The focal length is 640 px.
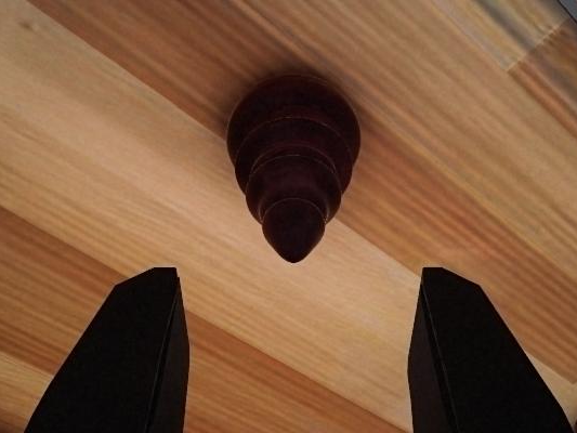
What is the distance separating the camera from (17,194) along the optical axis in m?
0.182

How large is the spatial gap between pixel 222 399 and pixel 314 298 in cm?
6.3

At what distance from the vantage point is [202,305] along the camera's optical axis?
0.210m

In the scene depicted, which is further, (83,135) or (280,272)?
(280,272)

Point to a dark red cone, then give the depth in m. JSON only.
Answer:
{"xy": [284, 191], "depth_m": 0.134}

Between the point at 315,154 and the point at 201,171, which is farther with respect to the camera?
the point at 201,171

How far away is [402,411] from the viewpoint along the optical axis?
24.4cm

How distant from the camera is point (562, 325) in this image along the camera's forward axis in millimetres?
214

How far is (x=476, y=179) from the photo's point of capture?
0.178m

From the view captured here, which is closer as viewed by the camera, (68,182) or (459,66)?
(459,66)

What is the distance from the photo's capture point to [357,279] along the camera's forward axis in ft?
0.663

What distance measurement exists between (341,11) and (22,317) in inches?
5.68

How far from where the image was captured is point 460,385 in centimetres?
9.3

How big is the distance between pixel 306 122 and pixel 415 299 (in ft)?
0.288

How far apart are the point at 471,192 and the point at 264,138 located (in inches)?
2.70

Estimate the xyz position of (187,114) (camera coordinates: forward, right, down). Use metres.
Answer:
(0.166, -0.026, -0.026)

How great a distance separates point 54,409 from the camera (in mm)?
90

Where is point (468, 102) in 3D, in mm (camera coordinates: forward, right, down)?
(164, 46, -29)
